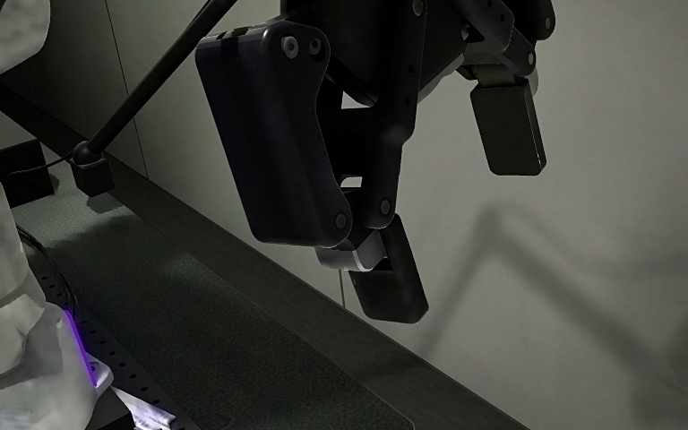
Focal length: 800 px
**How far is pixel 214,18 from me, looking through this camera? A rough figure will do.**
Approx. 3 feet.

**Tell me the distance from the viewpoint to pixel 435,275. A rough figure will do.**
Approx. 6 feet.

**distance camera pixel 623,129
A rough figure will do.**
Approx. 4 feet.

**What distance is pixel 612,64 from the camera at? A rough figure will do.**
Approx. 4 feet.

**From the camera, how far is pixel 466,292? A rough figure will do.**
Approx. 6 feet.

